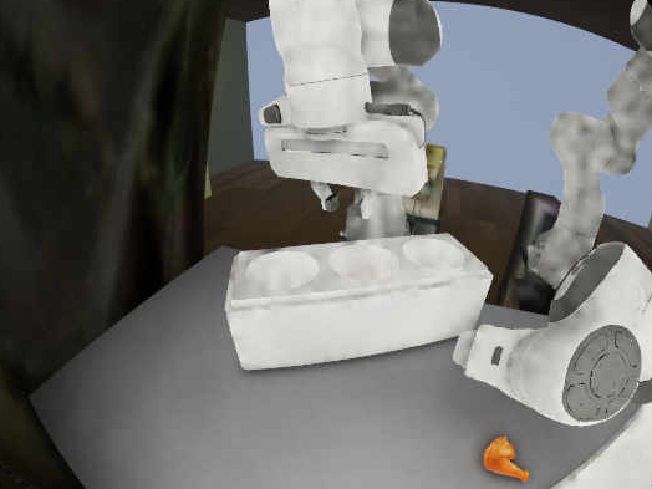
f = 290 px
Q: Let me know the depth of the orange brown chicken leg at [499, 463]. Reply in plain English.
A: About 22.2 cm.
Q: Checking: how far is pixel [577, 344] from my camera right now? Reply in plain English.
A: Roughly 13.4 cm.
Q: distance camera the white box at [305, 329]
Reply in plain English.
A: It's 36.7 cm away.
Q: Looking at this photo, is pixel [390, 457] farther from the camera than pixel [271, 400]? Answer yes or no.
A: no
